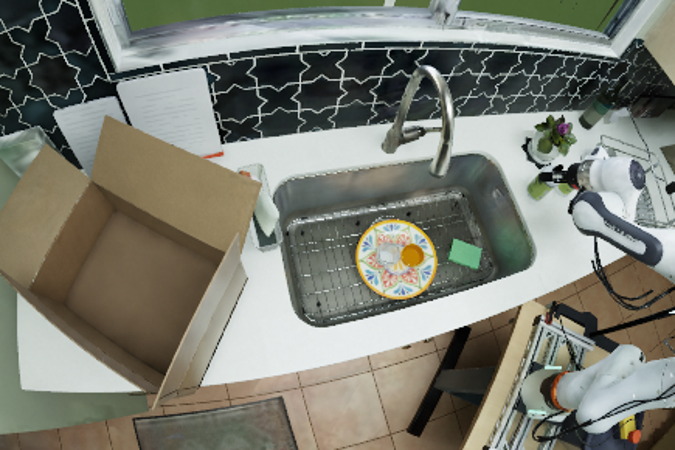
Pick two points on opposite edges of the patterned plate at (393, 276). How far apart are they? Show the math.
Actual size ≈ 26.5 cm
Opposite edges: (367, 229), (425, 288)
Apparent size = sqrt((425 - 367)^2 + (288 - 229)^2) = 83 px
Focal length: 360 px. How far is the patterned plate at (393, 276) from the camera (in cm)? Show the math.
Distance from the camera = focal length * actual size / apparent size = 360 * 26.5 / 83 = 114.9 cm
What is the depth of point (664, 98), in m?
1.34
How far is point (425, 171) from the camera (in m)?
1.15
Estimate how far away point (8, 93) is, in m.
0.51
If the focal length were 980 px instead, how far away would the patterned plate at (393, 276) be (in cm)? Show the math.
Distance from the camera = focal length * actual size / apparent size = 980 * 26.5 / 83 = 312.9 cm
